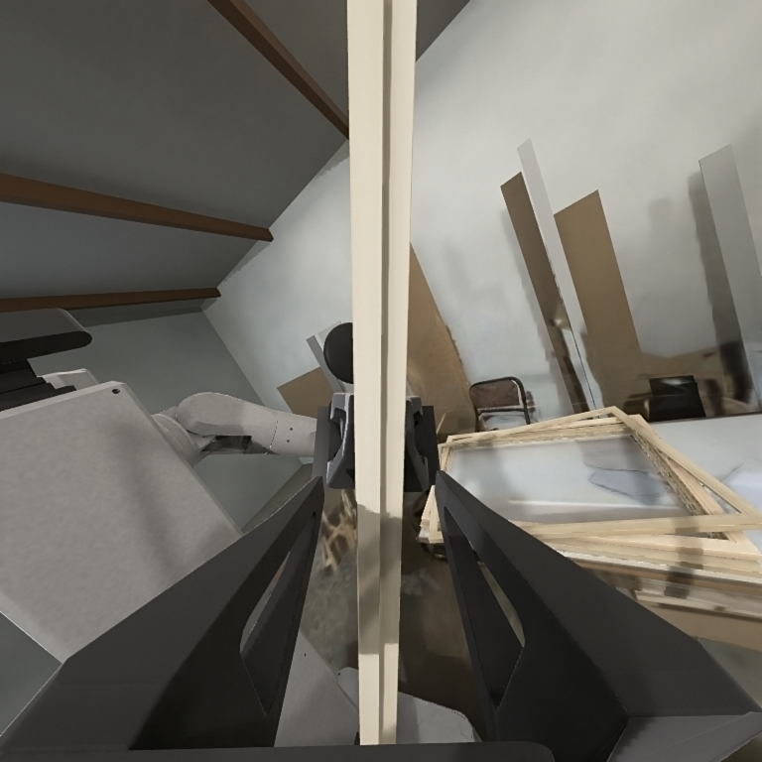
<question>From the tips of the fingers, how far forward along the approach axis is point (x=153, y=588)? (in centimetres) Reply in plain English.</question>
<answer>Along the gripper's pointing direction, point (x=153, y=588) lies ahead of the fingertips by 10.6 centimetres.</answer>
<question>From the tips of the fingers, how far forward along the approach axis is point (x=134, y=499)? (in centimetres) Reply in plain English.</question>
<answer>Along the gripper's pointing direction, point (x=134, y=499) lies ahead of the fingertips by 15.5 centimetres.</answer>
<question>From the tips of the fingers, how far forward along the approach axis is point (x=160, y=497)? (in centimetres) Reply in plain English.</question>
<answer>Along the gripper's pointing direction, point (x=160, y=497) lies ahead of the fingertips by 17.2 centimetres.</answer>
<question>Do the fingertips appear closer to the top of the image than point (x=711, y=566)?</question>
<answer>Yes.</answer>
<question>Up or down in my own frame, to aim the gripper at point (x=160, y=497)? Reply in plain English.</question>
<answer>For pointing at point (x=160, y=497), the required vertical shift in the gripper frame is down.</answer>
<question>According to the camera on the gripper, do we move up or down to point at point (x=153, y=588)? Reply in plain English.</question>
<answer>Per the wrist feed, pointing the jaws at point (x=153, y=588) needs a move down.</answer>
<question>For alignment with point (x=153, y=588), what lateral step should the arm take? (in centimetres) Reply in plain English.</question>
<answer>Seen from the wrist camera, point (x=153, y=588) is offset from the fingertips by 29.7 centimetres to the left.</answer>
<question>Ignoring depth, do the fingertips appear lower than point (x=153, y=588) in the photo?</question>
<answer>No.</answer>
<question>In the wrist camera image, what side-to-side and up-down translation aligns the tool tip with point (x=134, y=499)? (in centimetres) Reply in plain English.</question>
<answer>Before approaching point (x=134, y=499), the arm must first move 33.4 centimetres to the left and 17.6 centimetres down.</answer>
